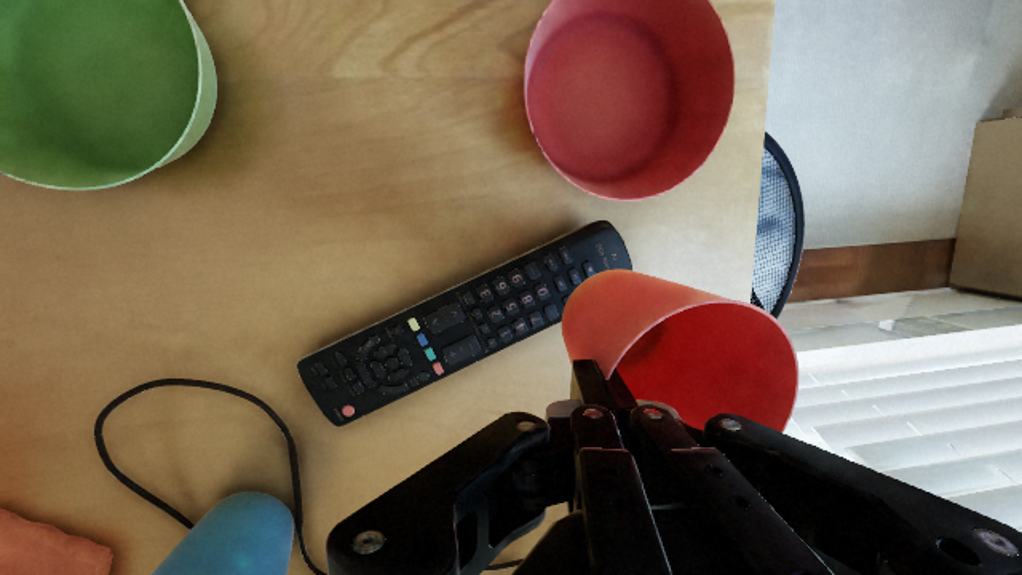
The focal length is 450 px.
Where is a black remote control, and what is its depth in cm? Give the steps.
Pixel: (360, 372)
Opposite edges: (311, 397), (625, 247)
Size in pixels = √((625 − 311)² + (397 − 247)²) = 348 px
Actual size ≈ 21.3 cm
Distance = focal length × actual size ÷ size in pixels = 450 × 21.3 ÷ 348 = 27.5 cm
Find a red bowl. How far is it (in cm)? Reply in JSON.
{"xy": [652, 112], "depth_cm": 29.1}
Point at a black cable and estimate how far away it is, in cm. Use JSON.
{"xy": [293, 468], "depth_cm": 30.1}
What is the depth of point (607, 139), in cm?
28.9
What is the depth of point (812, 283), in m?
1.239
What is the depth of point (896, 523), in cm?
8.5
